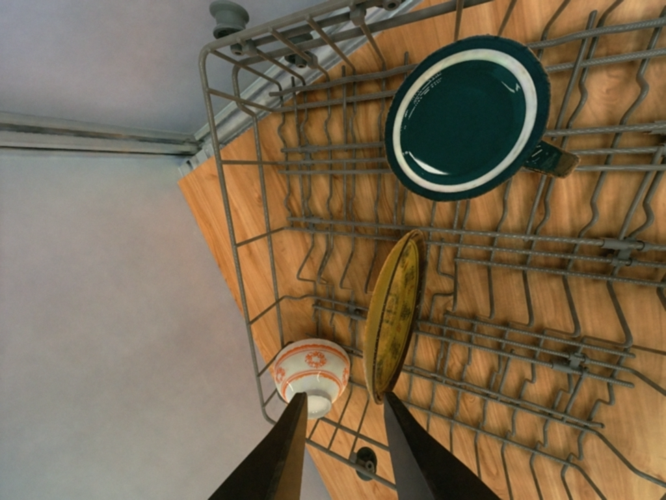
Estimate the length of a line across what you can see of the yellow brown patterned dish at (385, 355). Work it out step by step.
Actual size ≈ 12.2 cm
Edge pixels: (373, 400), (410, 231)
Apparent size = √((410 - 373)² + (400 - 231)²) = 173 px
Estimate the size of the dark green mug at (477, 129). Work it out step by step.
Actual size ≈ 8.0 cm
Edge pixels: (458, 40), (490, 191)
Apparent size = √((490 - 458)² + (191 - 40)²) = 154 px
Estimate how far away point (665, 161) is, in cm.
15.9
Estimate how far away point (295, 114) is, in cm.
25.4
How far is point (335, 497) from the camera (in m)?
0.505
